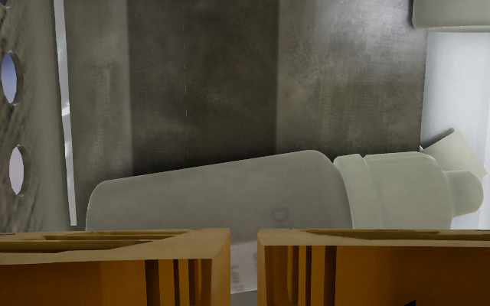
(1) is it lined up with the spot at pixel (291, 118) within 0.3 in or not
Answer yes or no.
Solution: No.
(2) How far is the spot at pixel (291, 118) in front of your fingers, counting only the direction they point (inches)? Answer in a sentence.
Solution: For the fingertips to be even with the spot at pixel (291, 118), the arm must advance 1 in.
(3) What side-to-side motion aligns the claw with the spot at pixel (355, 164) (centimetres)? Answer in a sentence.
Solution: Measured sideways from the fingers, the position of the spot at pixel (355, 164) is 2 cm to the right.
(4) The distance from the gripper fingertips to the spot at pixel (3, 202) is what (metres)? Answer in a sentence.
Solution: From the end effector fingertips to the spot at pixel (3, 202) it is 0.04 m.
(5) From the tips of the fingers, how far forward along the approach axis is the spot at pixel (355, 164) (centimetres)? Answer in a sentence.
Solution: The forward distance from the fingertips along the gripper's pointing direction to the spot at pixel (355, 164) is 1 cm.
